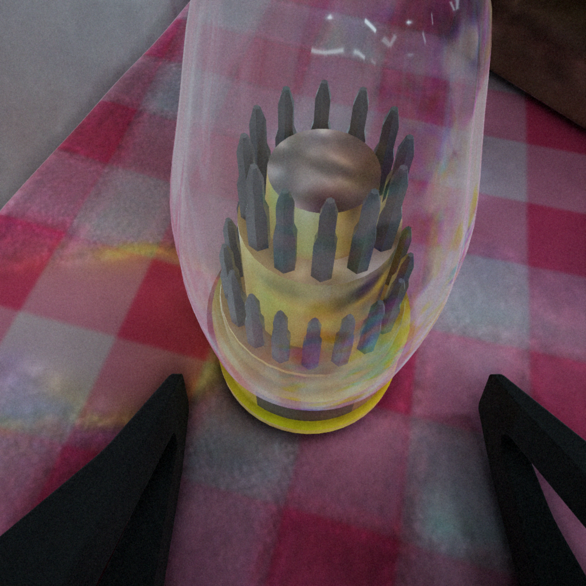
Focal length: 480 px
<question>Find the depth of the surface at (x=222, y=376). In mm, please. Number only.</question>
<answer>141</answer>
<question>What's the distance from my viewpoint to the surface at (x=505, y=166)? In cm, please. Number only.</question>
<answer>18.5</answer>
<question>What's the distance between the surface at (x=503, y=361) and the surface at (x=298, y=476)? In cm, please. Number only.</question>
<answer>7.0</answer>
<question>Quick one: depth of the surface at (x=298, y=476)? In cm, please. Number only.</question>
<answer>12.8</answer>
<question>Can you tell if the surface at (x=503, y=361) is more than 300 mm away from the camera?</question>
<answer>no</answer>
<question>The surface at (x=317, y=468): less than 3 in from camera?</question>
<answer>no</answer>
